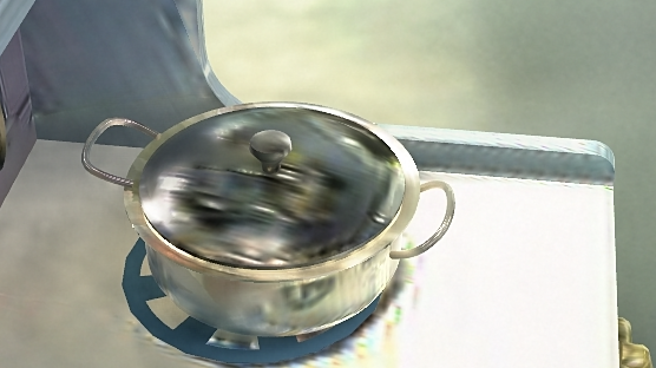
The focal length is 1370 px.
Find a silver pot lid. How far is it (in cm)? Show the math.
Location: (287, 166)
Endpoints: (139, 188), (404, 188)
Size in pixels = 404 - 139 = 265 px
Actual size ≈ 9.0 cm
Depth = focal length · actual size / size in pixels = 1370 · 9.0 / 265 = 46.5 cm
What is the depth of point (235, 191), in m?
0.458
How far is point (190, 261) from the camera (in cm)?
44.0
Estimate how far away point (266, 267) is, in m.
0.434
